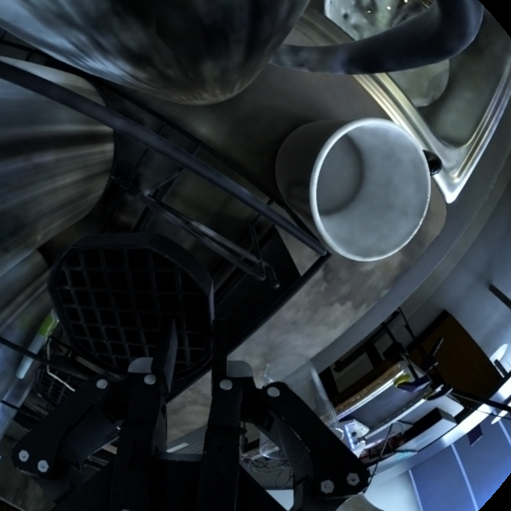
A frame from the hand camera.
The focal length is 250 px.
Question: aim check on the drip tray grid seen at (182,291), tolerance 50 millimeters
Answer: yes

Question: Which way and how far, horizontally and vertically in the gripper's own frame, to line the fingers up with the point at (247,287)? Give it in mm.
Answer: 36 millimeters right, 14 millimeters down

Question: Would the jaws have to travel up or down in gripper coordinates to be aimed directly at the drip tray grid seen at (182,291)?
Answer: up

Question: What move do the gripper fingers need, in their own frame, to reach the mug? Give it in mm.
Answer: 140 millimeters right, 64 millimeters up, 87 millimeters forward

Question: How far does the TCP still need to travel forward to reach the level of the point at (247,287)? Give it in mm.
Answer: 63 millimeters

